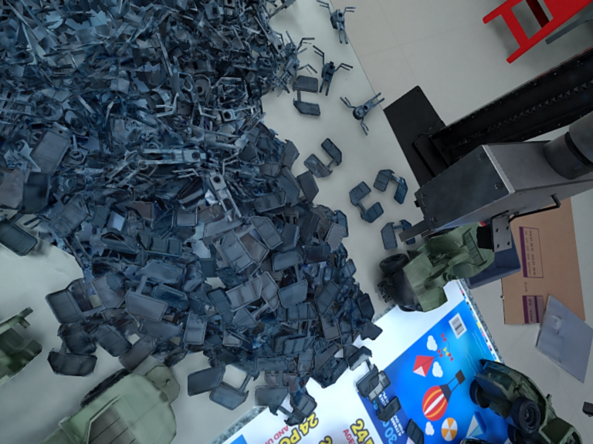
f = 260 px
Distance of the dark blue panel located at [393, 243] from the lens (centimetres)? 43.3 cm
From the grey board located at [560, 324], how far is the dark blue panel located at [393, 243] (centimetres)? 196.6 cm
Which has the lower depth value, the spot at [547, 365] or the spot at [188, 68]? the spot at [188, 68]
The grey board located at [560, 324] and the spot at [139, 436]: which one is nearer to the camera? the spot at [139, 436]
Does the gap between the lens and the spot at [155, 121] exceed 15 cm? Reply YES or NO. YES
is the spot at [81, 214] behind the spot at [526, 270] depth-wise
Reply YES or NO. NO
Is distance camera to the spot at [506, 331] smaller than 72 cm? Reply YES or NO. NO
